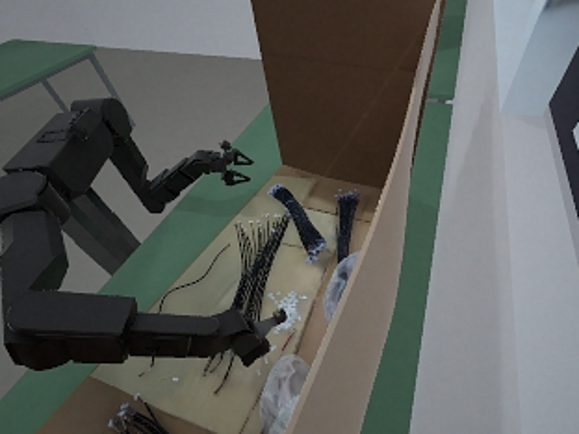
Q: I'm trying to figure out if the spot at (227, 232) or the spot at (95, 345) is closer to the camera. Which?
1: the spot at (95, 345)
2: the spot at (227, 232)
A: 1
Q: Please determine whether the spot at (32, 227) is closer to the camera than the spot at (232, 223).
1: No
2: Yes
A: 2
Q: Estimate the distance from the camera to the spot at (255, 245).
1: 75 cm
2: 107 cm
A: 2
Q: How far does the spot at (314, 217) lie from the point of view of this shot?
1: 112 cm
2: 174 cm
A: 1
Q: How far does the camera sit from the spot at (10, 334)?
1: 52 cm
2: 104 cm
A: 1
